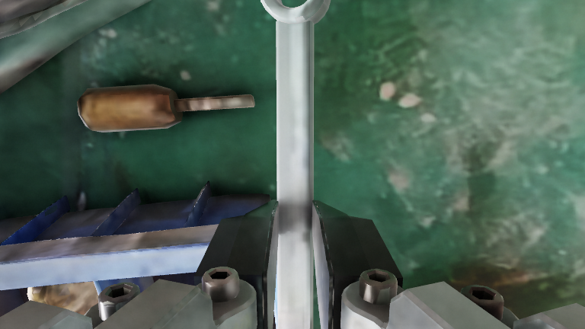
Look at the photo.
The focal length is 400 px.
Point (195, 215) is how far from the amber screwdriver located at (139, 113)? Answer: Approximately 7.2 centimetres.
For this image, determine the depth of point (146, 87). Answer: I'd estimate 25.3 centimetres.
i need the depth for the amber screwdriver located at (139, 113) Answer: About 24.5 centimetres from the camera.
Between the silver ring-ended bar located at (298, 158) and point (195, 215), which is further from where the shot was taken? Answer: Point (195, 215) sits farther back.
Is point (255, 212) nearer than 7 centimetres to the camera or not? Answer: Nope
